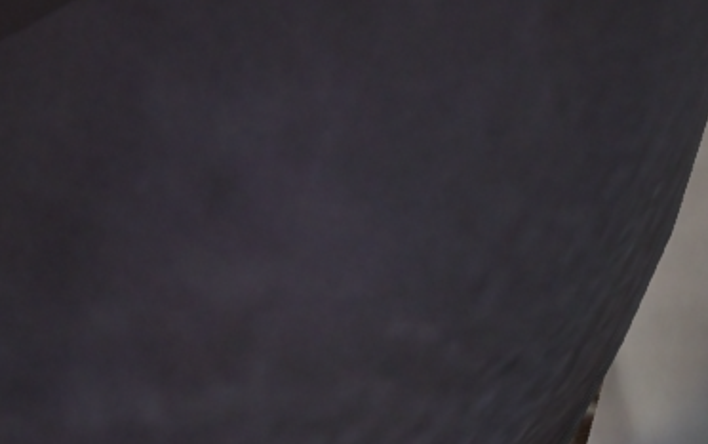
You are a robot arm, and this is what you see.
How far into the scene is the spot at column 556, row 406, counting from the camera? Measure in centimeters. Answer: roughly 6.5 centimeters
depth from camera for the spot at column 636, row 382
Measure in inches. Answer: roughly 20.3 inches
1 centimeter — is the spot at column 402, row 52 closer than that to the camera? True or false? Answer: false
